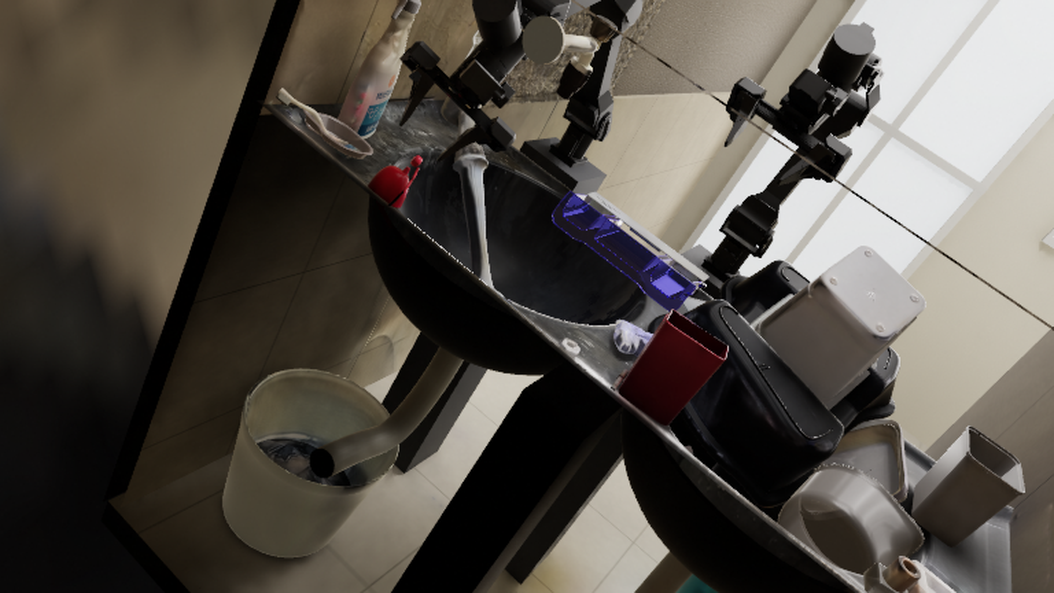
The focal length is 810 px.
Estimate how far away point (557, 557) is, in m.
1.991
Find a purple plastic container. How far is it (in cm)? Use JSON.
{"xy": [579, 216], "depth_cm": 133.9}
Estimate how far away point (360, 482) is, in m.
1.728
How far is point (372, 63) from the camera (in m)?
1.164
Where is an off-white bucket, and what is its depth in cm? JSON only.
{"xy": [313, 404], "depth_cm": 174.5}
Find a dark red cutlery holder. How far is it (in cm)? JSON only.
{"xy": [671, 369], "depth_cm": 96.9}
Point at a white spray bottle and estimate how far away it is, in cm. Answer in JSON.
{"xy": [369, 106], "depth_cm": 119.2}
